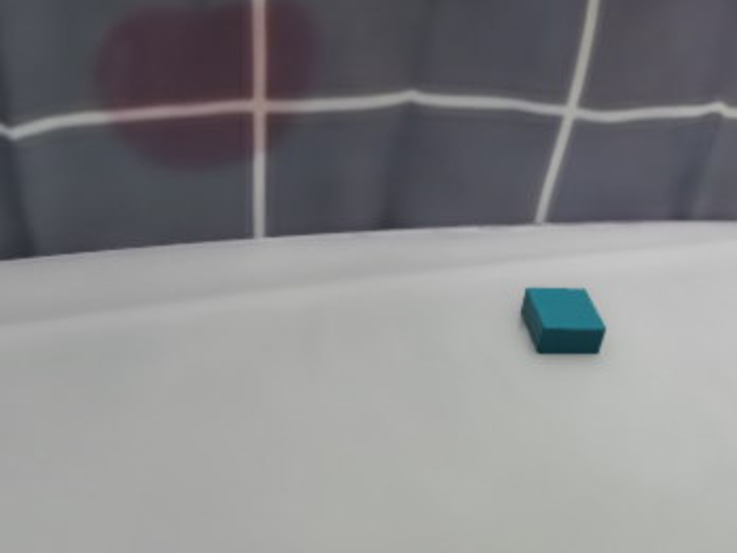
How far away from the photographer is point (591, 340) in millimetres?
360

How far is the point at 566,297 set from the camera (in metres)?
0.375

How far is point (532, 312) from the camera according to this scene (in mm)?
368

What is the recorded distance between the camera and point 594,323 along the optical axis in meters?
0.361

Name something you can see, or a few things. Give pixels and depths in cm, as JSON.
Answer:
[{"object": "small dark teal block", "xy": [568, 320], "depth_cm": 36.0}]

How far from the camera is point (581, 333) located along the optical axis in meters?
0.358

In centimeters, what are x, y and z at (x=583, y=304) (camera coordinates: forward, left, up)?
(37.2, -9.7, -1.1)

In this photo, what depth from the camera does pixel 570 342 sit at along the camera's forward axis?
0.360m

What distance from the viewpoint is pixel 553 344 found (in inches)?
14.13

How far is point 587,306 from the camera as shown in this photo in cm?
37.1

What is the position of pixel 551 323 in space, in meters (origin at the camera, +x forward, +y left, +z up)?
(0.357, -0.079, -0.019)
